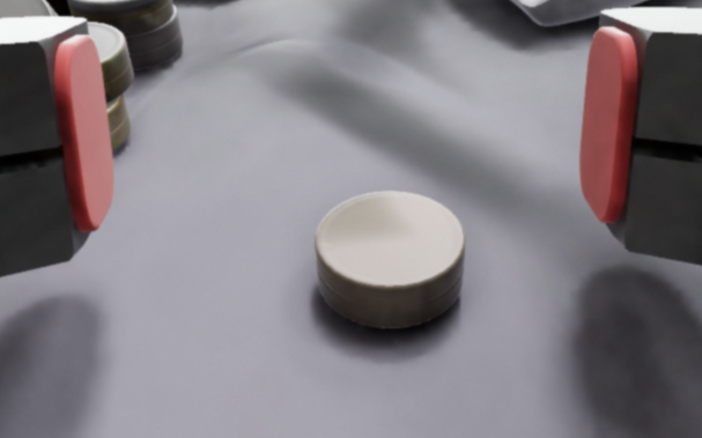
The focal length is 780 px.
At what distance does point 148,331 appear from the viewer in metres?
0.17

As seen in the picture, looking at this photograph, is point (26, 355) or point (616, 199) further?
point (26, 355)

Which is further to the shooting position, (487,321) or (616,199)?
(487,321)

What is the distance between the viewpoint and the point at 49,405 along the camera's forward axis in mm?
156

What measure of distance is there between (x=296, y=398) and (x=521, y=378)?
0.149 ft

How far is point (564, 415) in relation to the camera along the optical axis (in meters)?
0.15

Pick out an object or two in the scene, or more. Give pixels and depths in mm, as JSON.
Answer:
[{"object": "round cap", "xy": [386, 277], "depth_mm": 163}]

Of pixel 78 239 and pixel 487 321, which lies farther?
pixel 487 321

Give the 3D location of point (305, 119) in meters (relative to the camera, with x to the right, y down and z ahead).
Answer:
(-0.014, -0.030, 0.237)

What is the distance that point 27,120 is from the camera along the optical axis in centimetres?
12.6

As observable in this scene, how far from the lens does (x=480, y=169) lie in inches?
8.41

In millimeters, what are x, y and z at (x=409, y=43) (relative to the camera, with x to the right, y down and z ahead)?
(21, -62, 277)

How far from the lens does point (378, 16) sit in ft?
0.96

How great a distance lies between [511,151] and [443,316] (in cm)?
6.8

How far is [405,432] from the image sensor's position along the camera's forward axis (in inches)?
5.86

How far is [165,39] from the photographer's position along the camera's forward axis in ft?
0.87

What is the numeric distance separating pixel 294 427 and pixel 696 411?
0.08 meters

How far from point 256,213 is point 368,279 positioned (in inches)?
2.02
